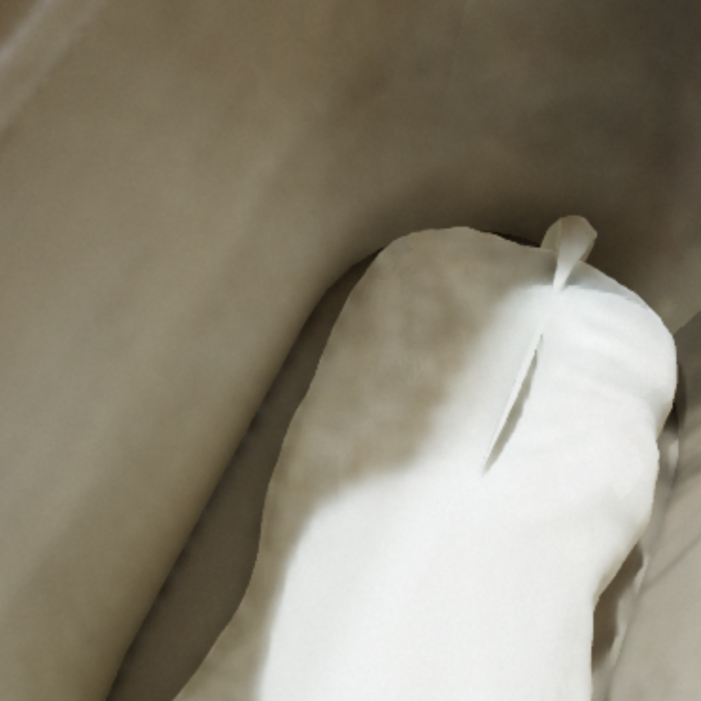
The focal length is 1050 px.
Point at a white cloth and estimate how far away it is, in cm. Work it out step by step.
Pixel: (427, 482)
Edges: (261, 525), (592, 639)
Size in pixels = sqrt((592 - 261)**2 + (639 - 525)**2) = 350 px
True size ~ 16.4 cm
Depth = focal length * true size / size in pixels = 1050 * 16.4 / 350 = 49.2 cm
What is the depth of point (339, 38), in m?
0.457
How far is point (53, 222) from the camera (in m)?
0.287
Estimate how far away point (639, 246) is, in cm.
63.1
